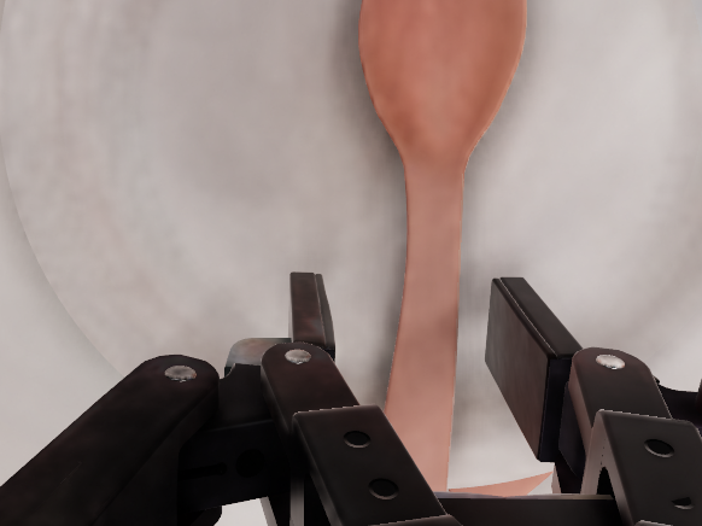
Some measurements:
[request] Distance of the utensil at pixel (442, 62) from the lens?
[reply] 6.7in.
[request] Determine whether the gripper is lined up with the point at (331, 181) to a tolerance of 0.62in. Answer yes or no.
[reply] No.
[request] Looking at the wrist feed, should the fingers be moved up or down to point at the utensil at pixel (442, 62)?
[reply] Up.
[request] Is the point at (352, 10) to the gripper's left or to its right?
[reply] Left.
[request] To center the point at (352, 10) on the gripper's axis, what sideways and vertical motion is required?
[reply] 0.5in to the left, 2.5in up.
